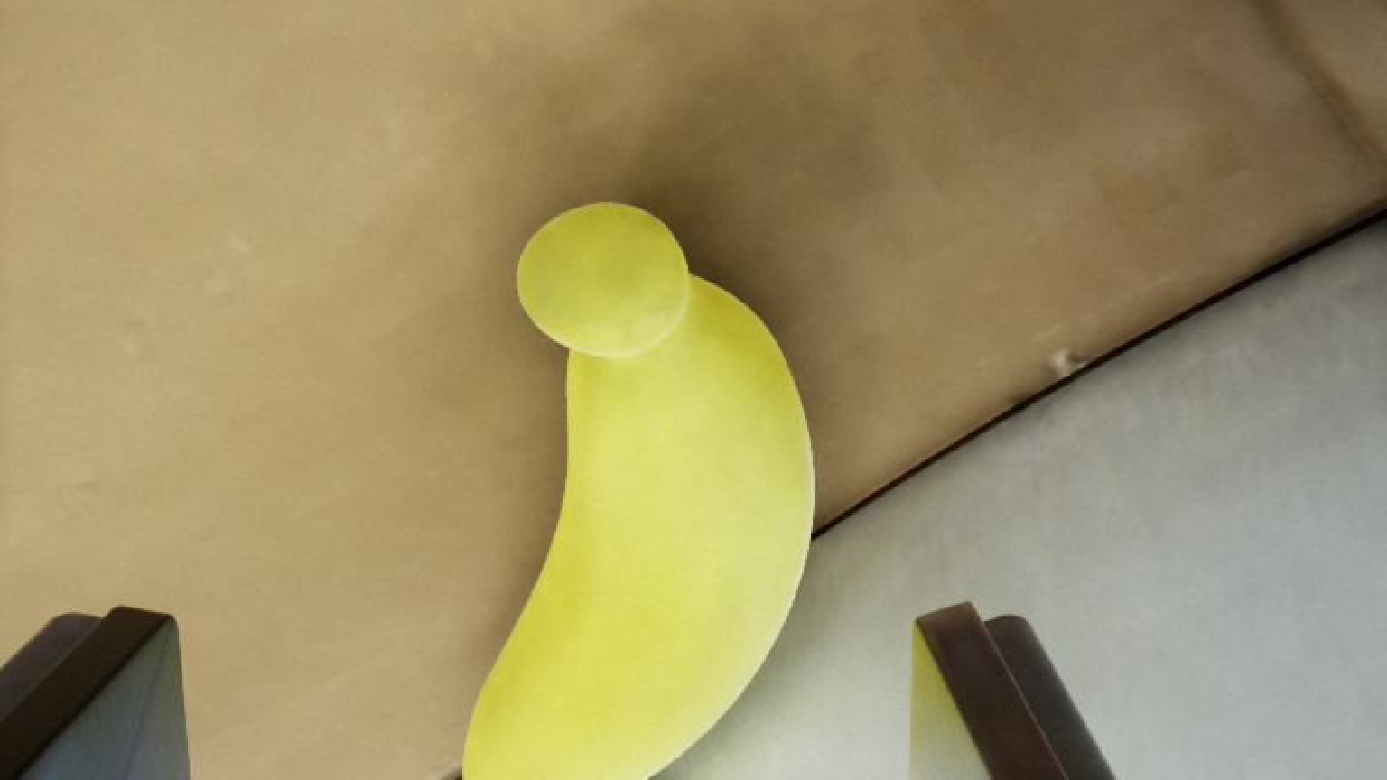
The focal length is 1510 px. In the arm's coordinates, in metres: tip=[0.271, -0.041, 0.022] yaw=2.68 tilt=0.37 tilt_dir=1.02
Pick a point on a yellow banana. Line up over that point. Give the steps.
Yellow banana: at (679, 557)
Where the gripper would land: (612, 301)
Offset right in the image ≈ 0.006 m
Offset up in the image ≈ -0.038 m
Image right, in the arm's axes = (cos(yaw), sin(yaw)) = (cos(2.68), sin(2.68)) = (-0.895, 0.445)
Image up, in the arm's axes = (-sin(yaw), cos(yaw)) = (-0.445, -0.895)
Move = offset right × image right + offset up × image up = 0.006 × (-0.895, 0.445) + (-0.038) × (-0.445, -0.895) = (0.012, 0.037) m
Goal = tip + move = (0.271, -0.041) + (0.012, 0.037) = (0.283, -0.004) m
Distance to move = √(0.012² + 0.037²) = 0.039 m
Already lined up (within 0.02 m)? 0.039 ≥ 0.02, so no
